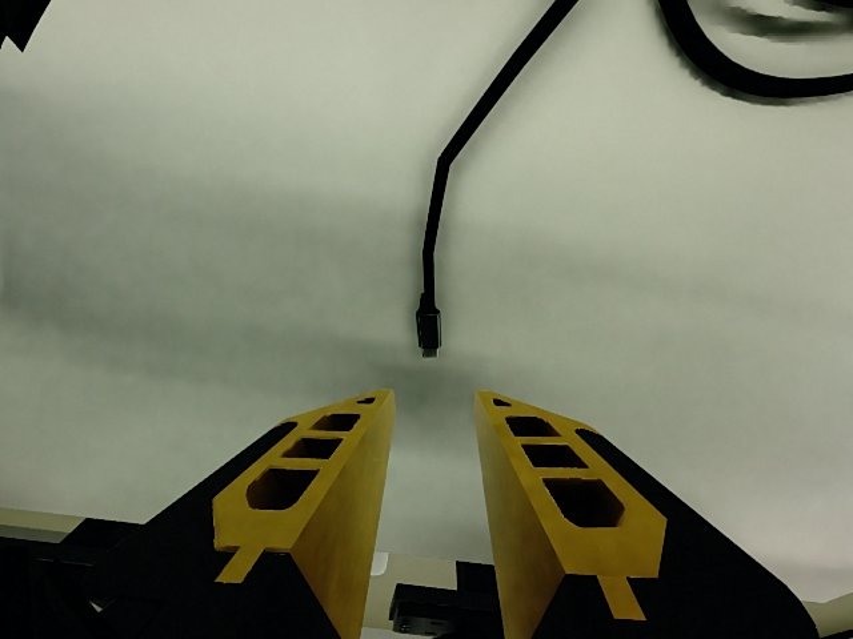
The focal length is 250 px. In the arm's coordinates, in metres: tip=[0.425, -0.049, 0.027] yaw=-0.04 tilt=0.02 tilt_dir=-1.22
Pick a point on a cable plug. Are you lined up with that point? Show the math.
Cable plug: pixel (431, 328)
Where the gripper would land: (433, 355)
Error right in the picture ≈ -0.001 m
Error up in the picture ≈ 0.017 m
Picture right, in the arm's axes = (cos(yaw), sin(yaw)) = (cos(-0.04), sin(-0.04)) = (0.999, -0.040)
Picture up, in the arm's axes = (-sin(yaw), cos(yaw)) = (0.040, 0.999)
Move = error right · picture right + error up · picture up = -0.001 · (0.999, -0.040) + 0.017 · (0.040, 0.999) = (0.000, 0.017) m
Goal = tip + move = (0.425, -0.049) + (0.000, 0.017) = (0.425, -0.032) m
Length of the move = √(0.000² + 0.017²) = 0.017 m
Lined up (within 0.02 m)? 0.017 < 0.02, so yes
